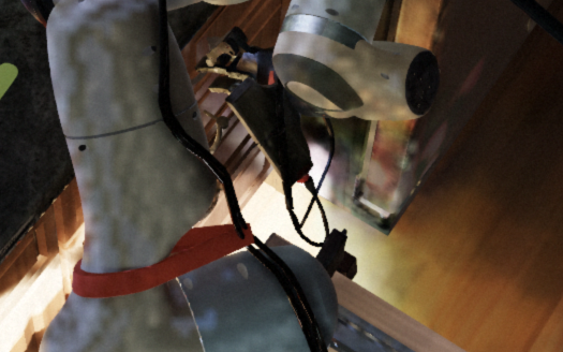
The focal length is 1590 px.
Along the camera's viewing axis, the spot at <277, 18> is 2.20 m out.
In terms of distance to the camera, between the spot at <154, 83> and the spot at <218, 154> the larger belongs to the spot at <218, 154>.
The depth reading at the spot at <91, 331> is 1.28 m.
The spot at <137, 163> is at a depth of 1.25 m.
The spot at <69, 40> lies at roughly 1.24 m from the camera.
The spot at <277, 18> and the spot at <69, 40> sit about 0.98 m from each other.
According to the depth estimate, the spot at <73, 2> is 1.25 m from the camera.
